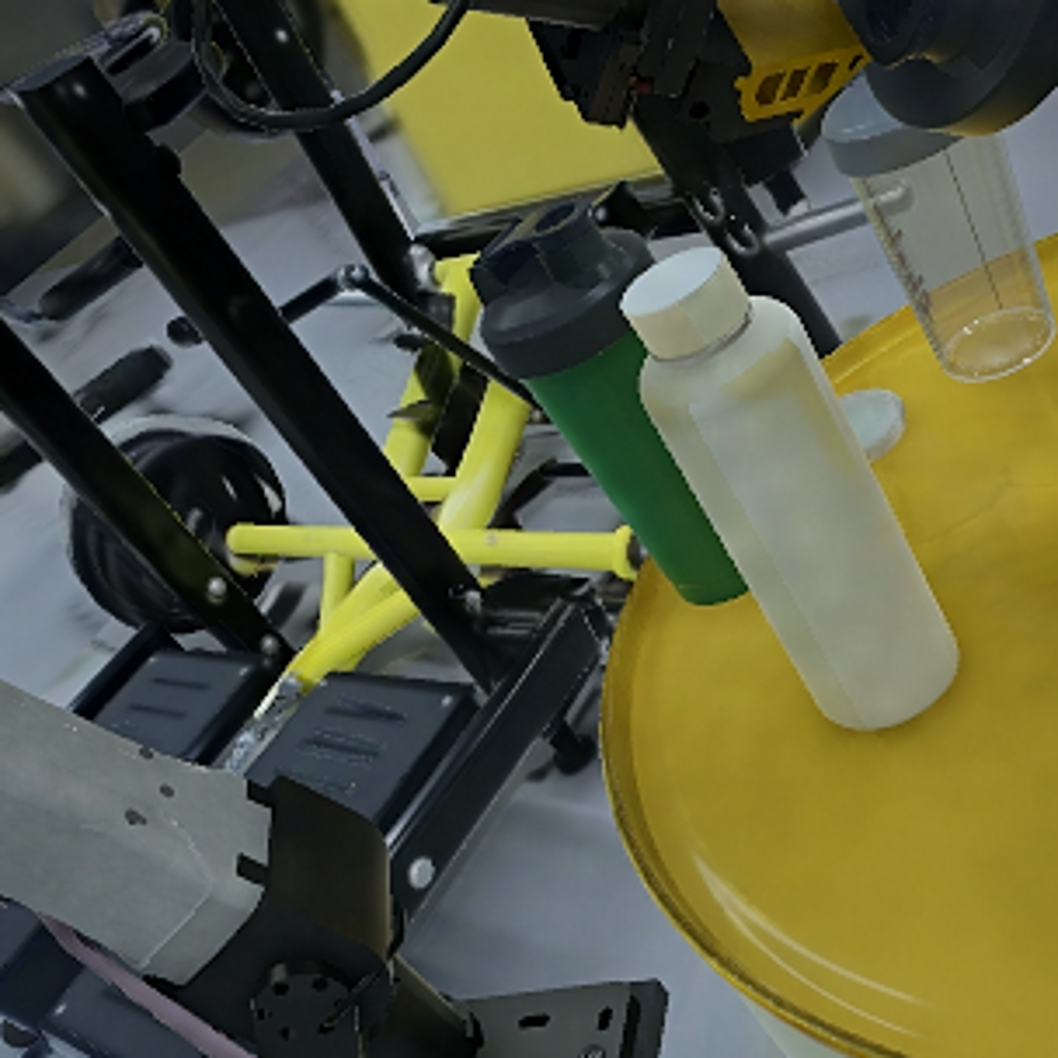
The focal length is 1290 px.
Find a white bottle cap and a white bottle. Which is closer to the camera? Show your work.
White bottle cap: at (687, 311), depth ≈ 48.2 cm
White bottle: at (843, 586), depth ≈ 54.6 cm
Depths: 48.2 < 54.6
Closer: white bottle cap
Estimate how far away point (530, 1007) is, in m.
0.548
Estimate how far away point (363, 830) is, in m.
0.502
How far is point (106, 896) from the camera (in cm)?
43.1
